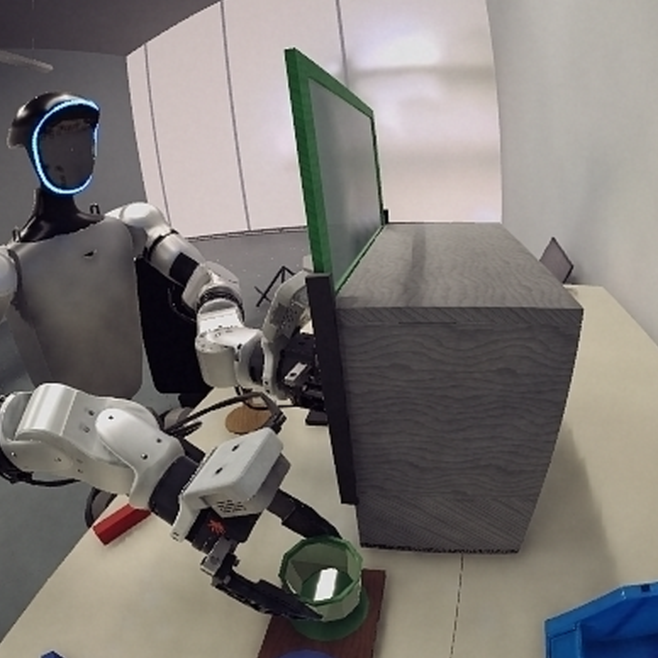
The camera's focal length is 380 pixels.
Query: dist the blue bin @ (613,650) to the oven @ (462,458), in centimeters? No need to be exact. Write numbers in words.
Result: twenty-one centimetres
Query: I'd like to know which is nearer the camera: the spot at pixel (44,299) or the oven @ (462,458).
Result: the oven @ (462,458)
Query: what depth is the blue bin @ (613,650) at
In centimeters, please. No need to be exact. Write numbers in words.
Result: sixteen centimetres
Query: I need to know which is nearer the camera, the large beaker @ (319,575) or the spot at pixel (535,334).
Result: the spot at pixel (535,334)
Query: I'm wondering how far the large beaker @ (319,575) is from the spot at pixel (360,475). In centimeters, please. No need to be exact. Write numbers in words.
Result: nine centimetres
